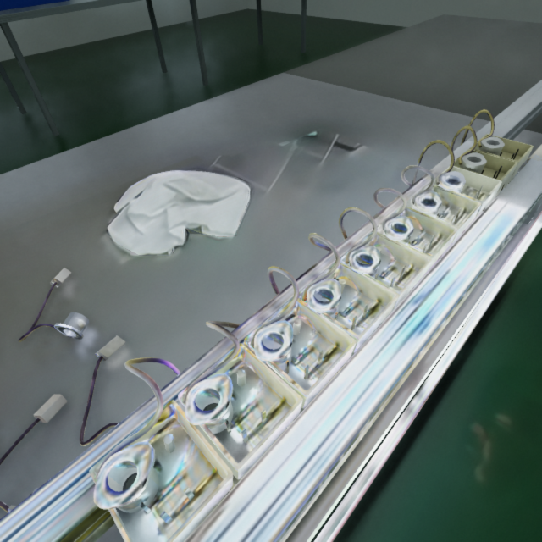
Q1. Which has the lower depth value, the surface at (x=301, y=343) or the aluminium rail seen at (x=256, y=508)?
[A] the aluminium rail seen at (x=256, y=508) [B] the surface at (x=301, y=343)
A1. [A] the aluminium rail seen at (x=256, y=508)

Q2. How far does the camera sit from the flanged ring component seen at (x=115, y=473)?
[A] 11.8 centimeters [B] 16.7 centimeters
A2. [B] 16.7 centimeters

Q3. Order the white cloth seen at (x=169, y=208) and the surface at (x=459, y=261) by distance to the camera: which is closest?
[A] the surface at (x=459, y=261) [B] the white cloth seen at (x=169, y=208)
A3. [A] the surface at (x=459, y=261)

Q4. How far is the surface at (x=223, y=466) from me, looking through this camera?
[A] 11.8 centimeters [B] 16.8 centimeters
A4. [B] 16.8 centimeters

Q5. The flanged ring component seen at (x=115, y=473) to the white cloth seen at (x=169, y=208), how far?
[A] 41.1 centimeters [B] 75.7 centimeters
A5. [A] 41.1 centimeters

Q6. Check: the surface at (x=89, y=458) nearer than 10 centimeters to camera?
[A] No [B] Yes
A6. [A] No

Q7. What's the 3D distance the aluminium rail seen at (x=256, y=508) to the surface at (x=378, y=363)?
[A] 5.6 centimeters [B] 39.0 centimeters [C] 20.5 centimeters [D] 10.7 centimeters
A7. [D] 10.7 centimeters

Q8. Compute the depth of the surface at (x=378, y=363) in camera coordinates.
[A] 22.2 centimeters [B] 15.6 centimeters
A8. [A] 22.2 centimeters

